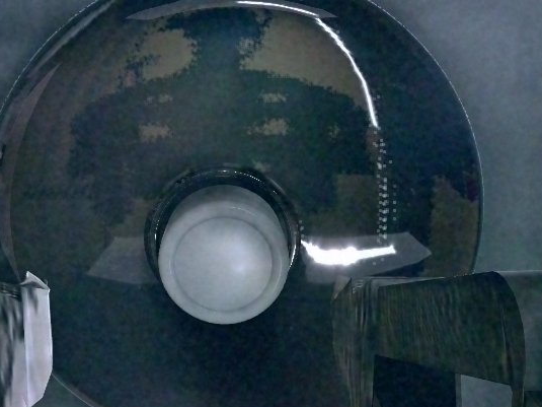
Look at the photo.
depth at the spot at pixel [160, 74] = 183 mm
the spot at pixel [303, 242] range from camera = 193 mm
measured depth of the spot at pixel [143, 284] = 194 mm
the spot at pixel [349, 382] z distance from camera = 139 mm
